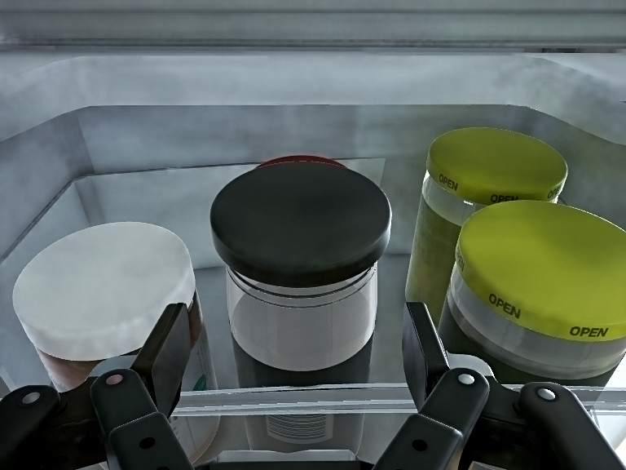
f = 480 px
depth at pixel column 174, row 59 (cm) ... 22.4
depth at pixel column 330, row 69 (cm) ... 22.8
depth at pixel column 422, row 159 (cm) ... 36.0
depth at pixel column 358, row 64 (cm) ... 22.6
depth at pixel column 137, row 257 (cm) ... 21.7
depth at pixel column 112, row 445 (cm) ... 10.0
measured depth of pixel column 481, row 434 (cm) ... 12.1
